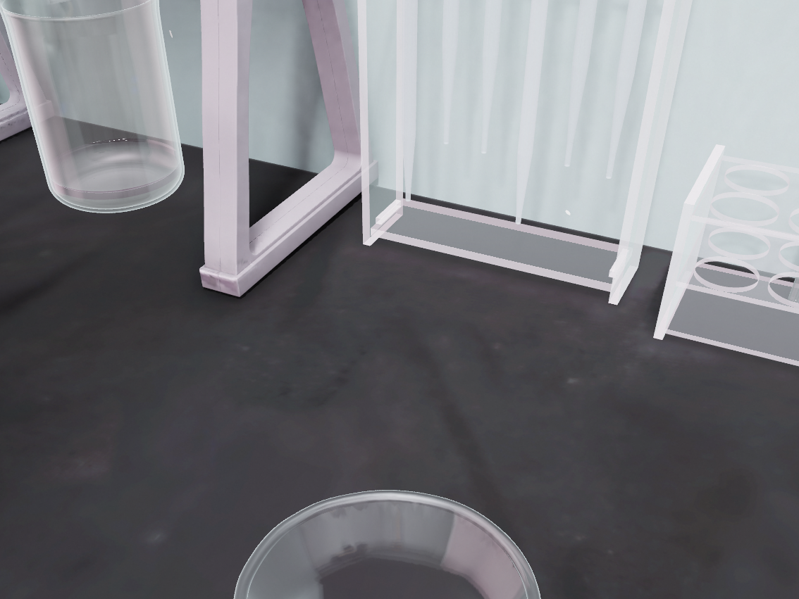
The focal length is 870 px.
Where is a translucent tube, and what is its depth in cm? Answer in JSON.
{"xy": [492, 48], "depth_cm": 43.6}
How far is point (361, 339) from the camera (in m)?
0.45
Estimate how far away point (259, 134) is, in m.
0.61
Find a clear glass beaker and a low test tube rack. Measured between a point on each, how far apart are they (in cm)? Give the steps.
Clear glass beaker: pixel (60, 31), depth ≈ 47.8 cm
Low test tube rack: pixel (719, 317), depth ≈ 44.9 cm
Offset across the image ≈ 38.5 cm
Depth offset = 47.8 − 44.9 = 2.9 cm
Distance = √(offset across the image² + depth offset²) = √(38.5² + 2.9²) = 38.6 cm
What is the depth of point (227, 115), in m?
0.43
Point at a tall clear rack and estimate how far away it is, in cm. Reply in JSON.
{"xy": [380, 107], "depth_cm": 48.3}
